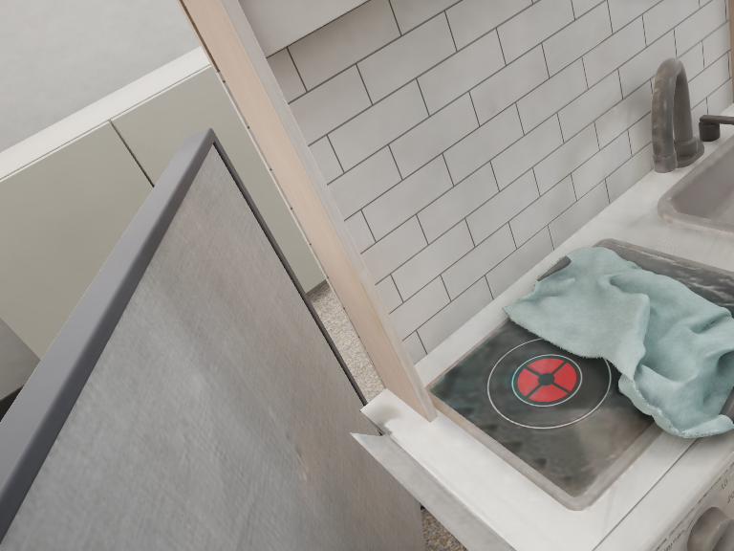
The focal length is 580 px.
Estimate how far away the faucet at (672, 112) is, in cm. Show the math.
Physical size ≈ 11.3 cm
Edges: (669, 57), (675, 168)
Size in the image = √((675 - 669)² + (168 - 57)²) = 111 px
Depth = focal length × physical size / size in the image = 580 × 11.3 / 111 = 59.0 cm
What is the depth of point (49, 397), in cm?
31.7
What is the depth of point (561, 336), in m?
0.531
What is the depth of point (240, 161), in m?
1.505
